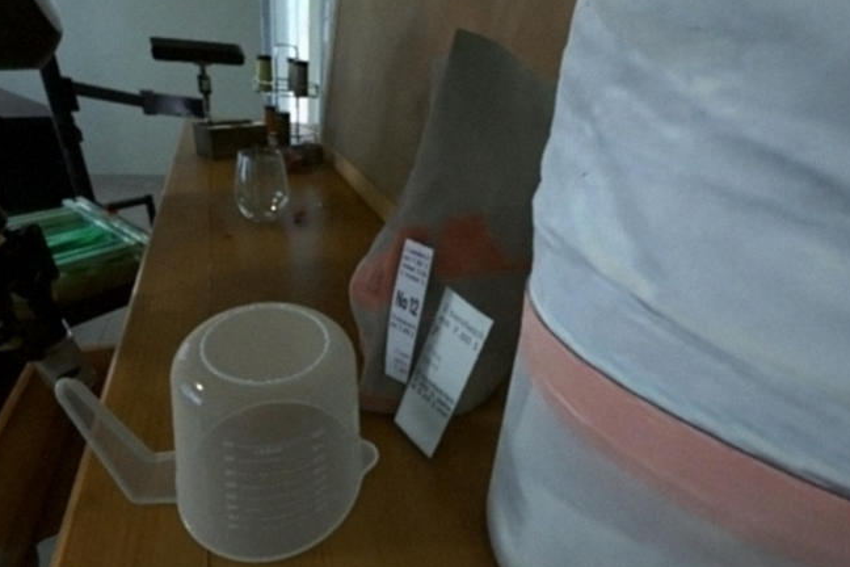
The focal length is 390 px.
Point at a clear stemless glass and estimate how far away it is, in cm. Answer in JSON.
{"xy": [268, 184], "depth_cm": 63.4}
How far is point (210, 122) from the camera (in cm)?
87.1
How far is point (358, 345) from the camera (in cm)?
43.0
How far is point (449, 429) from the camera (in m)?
0.347
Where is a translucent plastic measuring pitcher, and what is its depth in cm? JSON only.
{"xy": [255, 435], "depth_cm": 19.9}
